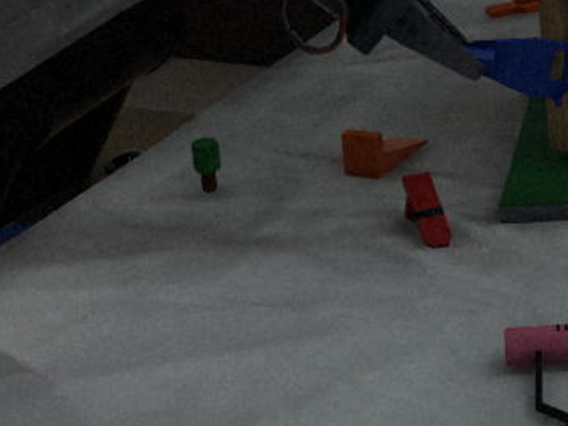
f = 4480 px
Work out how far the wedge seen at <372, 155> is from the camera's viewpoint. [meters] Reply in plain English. It's about 2.98 m away.
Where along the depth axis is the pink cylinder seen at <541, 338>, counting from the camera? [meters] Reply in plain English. It's about 2.66 m away.
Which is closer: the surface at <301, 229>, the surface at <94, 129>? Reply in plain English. The surface at <301, 229> is nearer the lens.
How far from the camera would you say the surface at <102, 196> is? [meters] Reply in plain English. I'd say 3.01 m.
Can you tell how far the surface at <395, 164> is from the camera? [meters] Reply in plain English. The camera is 3.00 m from the surface at <395, 164>.
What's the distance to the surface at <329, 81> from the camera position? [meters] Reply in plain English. It's 3.18 m away.
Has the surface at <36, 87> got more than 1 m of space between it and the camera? Yes
